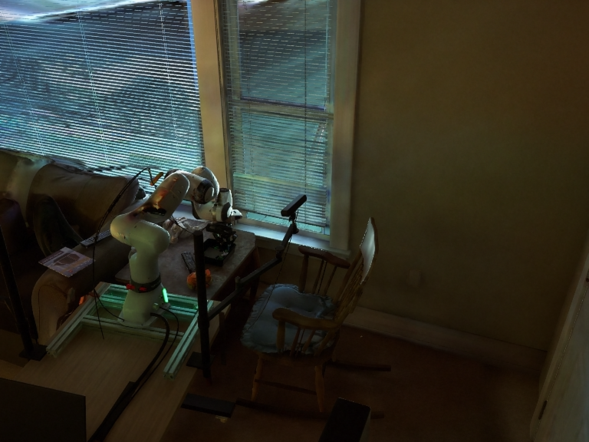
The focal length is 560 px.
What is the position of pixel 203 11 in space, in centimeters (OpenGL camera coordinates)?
(-44.0, 101.6, -272.0)

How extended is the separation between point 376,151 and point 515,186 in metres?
0.66

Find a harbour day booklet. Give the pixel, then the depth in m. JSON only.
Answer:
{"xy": [64, 265], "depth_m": 2.624}

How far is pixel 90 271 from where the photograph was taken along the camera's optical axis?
8.710 ft

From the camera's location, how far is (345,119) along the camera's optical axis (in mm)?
2719

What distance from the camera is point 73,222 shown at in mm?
3097

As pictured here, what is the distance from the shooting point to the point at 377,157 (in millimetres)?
2776

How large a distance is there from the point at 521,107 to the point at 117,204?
2.06m

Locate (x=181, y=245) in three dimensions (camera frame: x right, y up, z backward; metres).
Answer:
(-0.614, -0.131, -3.050)

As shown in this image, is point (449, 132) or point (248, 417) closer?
point (449, 132)

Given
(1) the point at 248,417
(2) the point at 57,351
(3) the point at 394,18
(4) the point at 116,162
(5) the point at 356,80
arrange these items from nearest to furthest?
(2) the point at 57,351 → (3) the point at 394,18 → (5) the point at 356,80 → (1) the point at 248,417 → (4) the point at 116,162

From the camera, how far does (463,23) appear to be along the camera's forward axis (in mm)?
2335

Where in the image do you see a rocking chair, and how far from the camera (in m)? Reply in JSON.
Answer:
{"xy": [353, 292], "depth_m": 2.463}

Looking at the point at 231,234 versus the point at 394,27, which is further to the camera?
the point at 231,234

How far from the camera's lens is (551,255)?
2.69m

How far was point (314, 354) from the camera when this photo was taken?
8.479ft

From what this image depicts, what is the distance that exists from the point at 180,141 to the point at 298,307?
119.1 centimetres

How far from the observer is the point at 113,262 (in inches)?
109.72

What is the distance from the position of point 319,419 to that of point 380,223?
3.392 ft

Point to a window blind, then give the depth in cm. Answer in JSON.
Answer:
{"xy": [278, 185], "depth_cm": 307.0}
